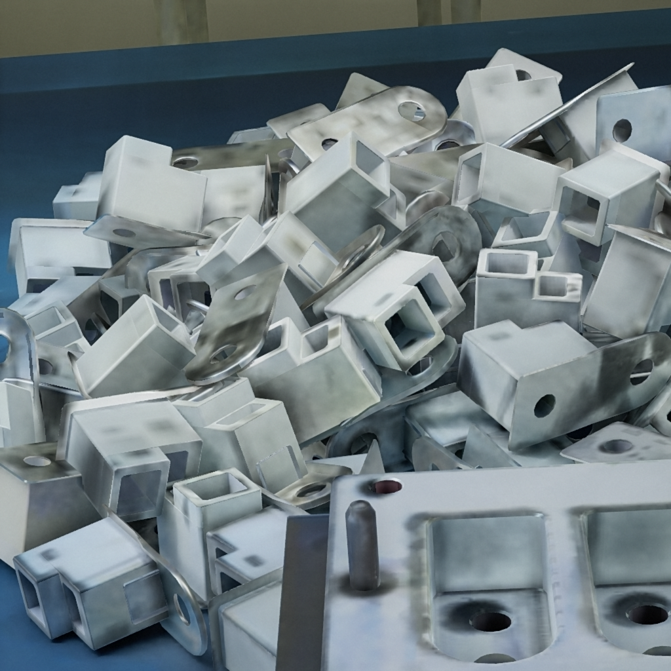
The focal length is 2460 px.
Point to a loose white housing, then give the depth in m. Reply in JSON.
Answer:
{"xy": [98, 563], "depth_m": 0.505}

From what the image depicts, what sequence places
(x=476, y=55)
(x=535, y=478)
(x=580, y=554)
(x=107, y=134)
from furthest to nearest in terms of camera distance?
(x=476, y=55) > (x=107, y=134) > (x=535, y=478) > (x=580, y=554)

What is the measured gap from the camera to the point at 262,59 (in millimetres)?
877

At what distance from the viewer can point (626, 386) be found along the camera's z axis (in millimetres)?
542

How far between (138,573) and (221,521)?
2.2 centimetres

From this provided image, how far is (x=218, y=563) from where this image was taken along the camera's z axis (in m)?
0.50

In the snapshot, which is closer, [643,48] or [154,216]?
[154,216]

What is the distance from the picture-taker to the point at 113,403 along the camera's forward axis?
21.11 inches

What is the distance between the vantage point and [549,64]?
2.789 feet

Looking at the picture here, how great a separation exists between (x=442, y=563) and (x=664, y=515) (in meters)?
0.04

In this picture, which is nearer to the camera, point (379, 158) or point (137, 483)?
point (137, 483)

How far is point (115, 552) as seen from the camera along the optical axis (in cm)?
50.8

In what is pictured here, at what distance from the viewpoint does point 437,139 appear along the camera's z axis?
65.2 cm

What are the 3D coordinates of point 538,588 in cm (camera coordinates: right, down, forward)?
(3.5, 4.4, 42.4)

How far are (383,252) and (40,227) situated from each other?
0.468ft

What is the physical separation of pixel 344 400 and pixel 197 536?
51 millimetres

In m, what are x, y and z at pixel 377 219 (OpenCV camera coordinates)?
(0.010, -0.028, 0.587)

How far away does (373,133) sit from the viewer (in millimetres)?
635
